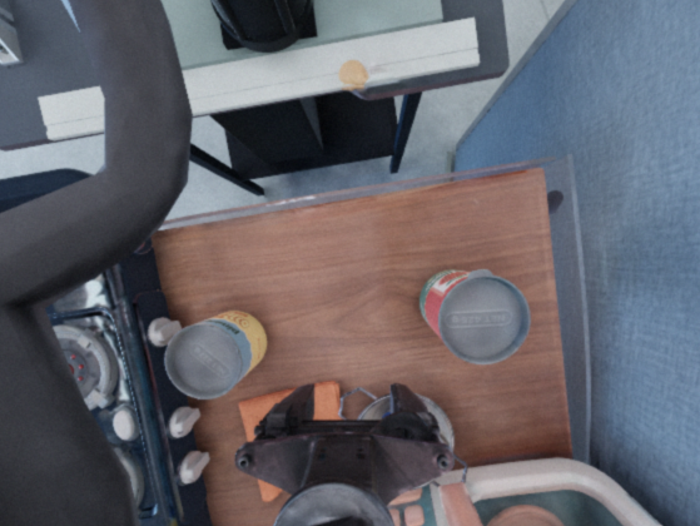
Checking: how far is pixel (614, 490) from the tomato can near (483, 322) in inches? Reply in plain English.
Approximately 8.2 in.
I'd like the distance from the camera to pixel (77, 218). I need it in inches. Reply in plain English.
0.7 in from the camera.
What is the distance between the camera and the tomato can near (483, 322) in inches? Reply in plain English.
Roughly 7.5 in.
How far off is pixel (306, 475) from whoever took this picture in inches? Reply in plain English.
I'd say 3.9 in.
Please tell me the depth of pixel (114, 346) as seen from the camera. I need it in inches. Reply in plain English.
Close to 10.0 in.
What depth would a depth sensor at the camera report for pixel (472, 331) in inches? Reply in plain English.
Around 7.6 in.
